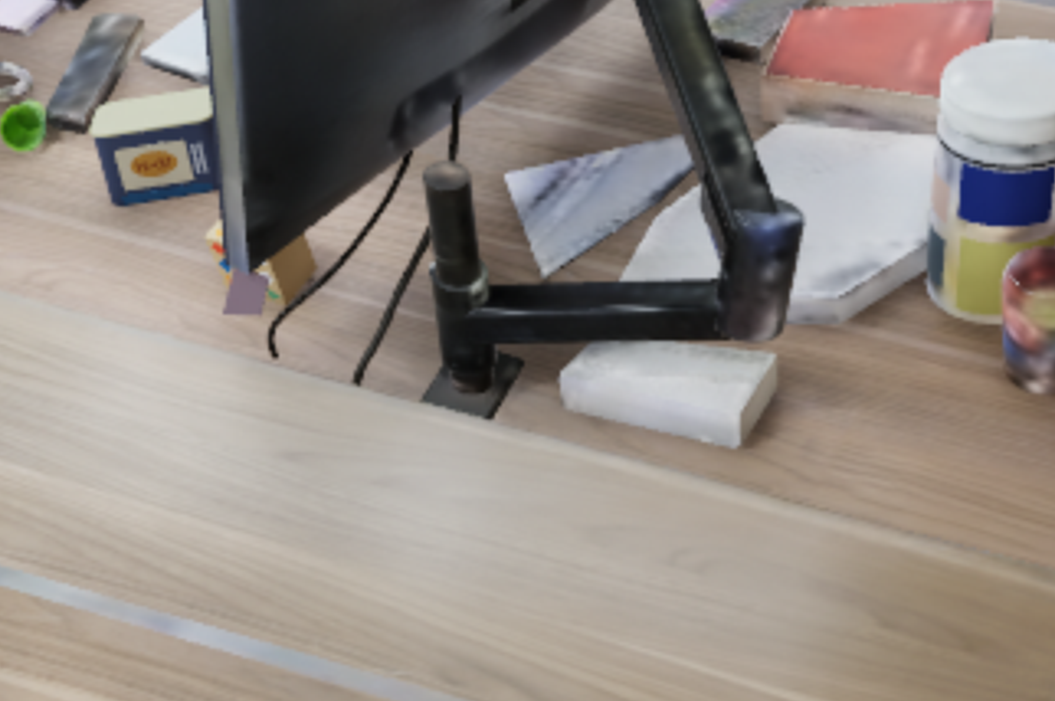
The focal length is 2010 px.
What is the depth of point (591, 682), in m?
1.333
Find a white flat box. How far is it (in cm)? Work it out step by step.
Position in the image: (670, 384)
Endpoints: (560, 378), (769, 402)
Span in pixels = sqrt((769 - 560)^2 + (402 - 378)^2) = 210 px
Real span: about 16.3 cm
Depth = focal length * real span / span in pixels = 2010 * 16.3 / 210 = 156.0 cm
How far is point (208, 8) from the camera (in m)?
1.363
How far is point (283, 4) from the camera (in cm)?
138.6
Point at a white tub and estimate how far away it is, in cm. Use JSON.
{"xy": [1030, 155], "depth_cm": 153.3}
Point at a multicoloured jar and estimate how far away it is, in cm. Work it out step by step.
Position in the image: (1030, 319)
Endpoints: (1046, 245), (1046, 395)
Span in pixels = 395 - 245 = 150 px
Real span: about 11.8 cm
Depth = focal length * real span / span in pixels = 2010 * 11.8 / 150 = 158.1 cm
